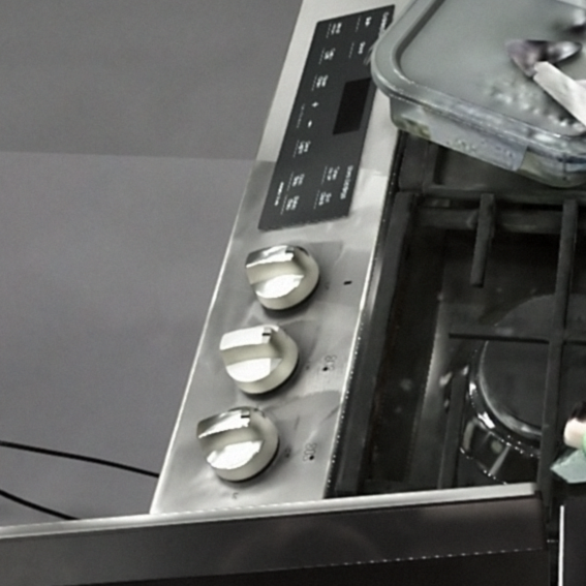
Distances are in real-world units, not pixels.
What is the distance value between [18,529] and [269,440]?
294 millimetres

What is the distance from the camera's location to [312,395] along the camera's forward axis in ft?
2.682

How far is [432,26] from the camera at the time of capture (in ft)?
2.936

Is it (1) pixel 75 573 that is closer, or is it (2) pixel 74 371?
(1) pixel 75 573

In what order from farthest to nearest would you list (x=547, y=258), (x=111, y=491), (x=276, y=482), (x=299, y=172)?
(x=111, y=491)
(x=299, y=172)
(x=547, y=258)
(x=276, y=482)

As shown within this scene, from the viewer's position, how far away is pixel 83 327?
2096 mm

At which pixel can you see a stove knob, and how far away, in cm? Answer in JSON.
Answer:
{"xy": [252, 348], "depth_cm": 82.1}

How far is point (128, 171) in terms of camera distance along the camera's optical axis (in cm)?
231.6

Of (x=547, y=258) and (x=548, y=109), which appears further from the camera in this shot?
(x=547, y=258)

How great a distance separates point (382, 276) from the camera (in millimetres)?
834

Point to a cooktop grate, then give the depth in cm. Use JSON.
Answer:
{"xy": [431, 218], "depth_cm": 88.3}

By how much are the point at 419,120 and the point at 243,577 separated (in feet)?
1.465

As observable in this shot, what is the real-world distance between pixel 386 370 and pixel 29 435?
1268 mm

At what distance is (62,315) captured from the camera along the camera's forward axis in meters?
2.120

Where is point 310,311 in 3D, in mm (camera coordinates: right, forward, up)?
(13, 868, -14)

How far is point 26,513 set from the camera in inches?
74.18

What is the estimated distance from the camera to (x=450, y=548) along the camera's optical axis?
0.471 metres

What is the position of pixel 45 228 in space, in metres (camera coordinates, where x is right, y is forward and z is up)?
(-0.457, 2.257, 0.118)

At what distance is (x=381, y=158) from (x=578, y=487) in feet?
1.001
